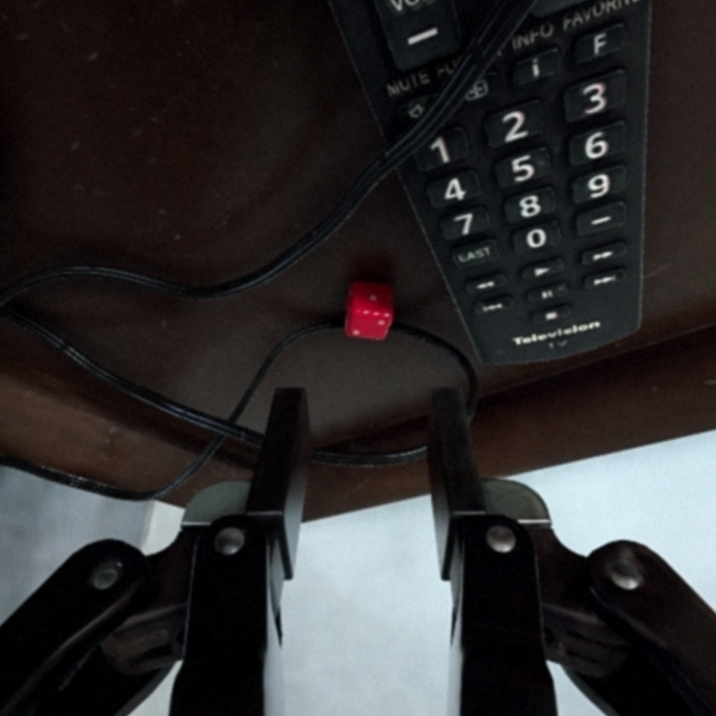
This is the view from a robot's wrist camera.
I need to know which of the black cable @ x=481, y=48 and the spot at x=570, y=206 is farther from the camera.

spot at x=570, y=206

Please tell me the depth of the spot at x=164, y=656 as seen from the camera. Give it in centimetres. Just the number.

9.3

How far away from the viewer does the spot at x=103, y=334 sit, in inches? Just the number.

8.4

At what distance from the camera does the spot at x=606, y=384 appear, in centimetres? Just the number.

21.9

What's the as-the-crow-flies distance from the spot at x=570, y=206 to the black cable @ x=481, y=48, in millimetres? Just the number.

49

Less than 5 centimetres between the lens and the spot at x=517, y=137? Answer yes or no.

no

